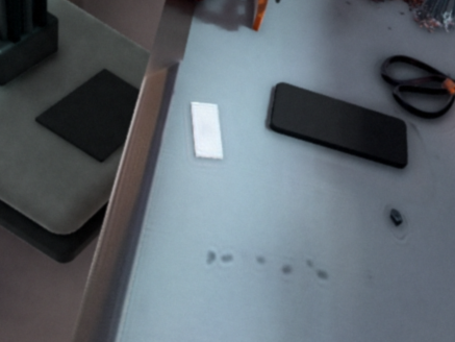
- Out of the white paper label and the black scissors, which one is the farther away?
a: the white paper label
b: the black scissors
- b: the black scissors
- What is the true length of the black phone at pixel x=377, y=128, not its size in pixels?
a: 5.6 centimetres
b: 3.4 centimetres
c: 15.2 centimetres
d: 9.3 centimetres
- c: 15.2 centimetres
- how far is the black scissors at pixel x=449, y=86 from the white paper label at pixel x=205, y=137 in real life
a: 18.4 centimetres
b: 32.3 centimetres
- b: 32.3 centimetres
